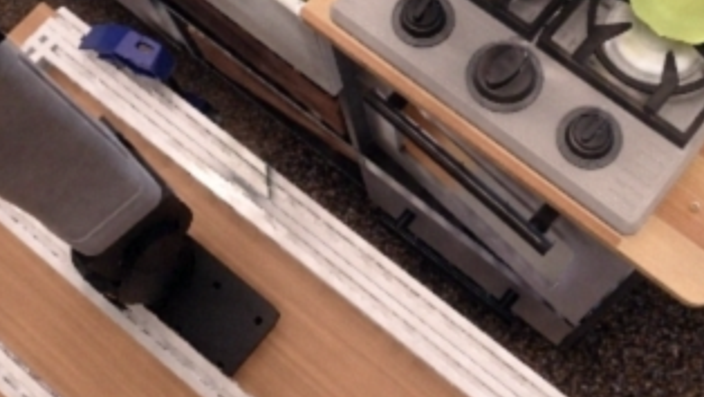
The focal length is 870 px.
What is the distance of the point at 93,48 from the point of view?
65.8 cm

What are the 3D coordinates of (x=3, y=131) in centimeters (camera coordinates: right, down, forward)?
(-14.3, -2.8, 37.6)

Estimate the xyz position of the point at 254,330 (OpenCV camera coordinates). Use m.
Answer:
(-0.066, 0.092, 0.621)

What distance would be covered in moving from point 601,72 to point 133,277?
36.4 centimetres

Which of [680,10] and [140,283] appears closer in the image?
[140,283]

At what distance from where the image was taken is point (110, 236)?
495mm

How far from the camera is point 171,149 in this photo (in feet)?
2.14

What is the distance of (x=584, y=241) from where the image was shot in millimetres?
687

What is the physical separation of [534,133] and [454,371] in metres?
0.18

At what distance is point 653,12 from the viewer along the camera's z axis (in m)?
0.62

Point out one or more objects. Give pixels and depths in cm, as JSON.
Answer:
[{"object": "stove knob", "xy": [512, 63], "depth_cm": 62.8}]

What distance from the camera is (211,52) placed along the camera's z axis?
119.8cm

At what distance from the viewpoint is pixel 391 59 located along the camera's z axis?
2.194 ft

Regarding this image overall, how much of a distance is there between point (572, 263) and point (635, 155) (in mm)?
165

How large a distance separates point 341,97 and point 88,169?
45.8cm

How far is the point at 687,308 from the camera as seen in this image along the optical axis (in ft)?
3.65
